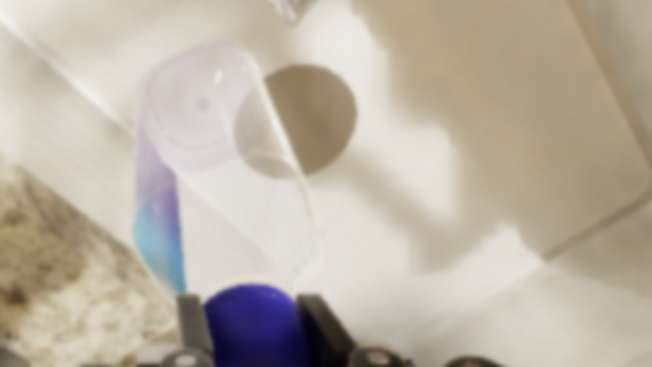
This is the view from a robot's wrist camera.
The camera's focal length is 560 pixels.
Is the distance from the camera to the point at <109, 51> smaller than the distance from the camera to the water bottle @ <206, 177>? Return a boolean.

False

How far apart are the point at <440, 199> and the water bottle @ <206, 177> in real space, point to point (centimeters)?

46.2 cm.

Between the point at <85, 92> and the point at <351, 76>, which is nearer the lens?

The point at <85, 92>.

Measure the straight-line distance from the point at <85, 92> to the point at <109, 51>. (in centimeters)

3.9 cm.

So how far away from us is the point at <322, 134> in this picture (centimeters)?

53.2 cm.

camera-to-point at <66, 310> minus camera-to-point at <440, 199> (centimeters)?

-32.1 cm.

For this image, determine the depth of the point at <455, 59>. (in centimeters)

53.6 cm.

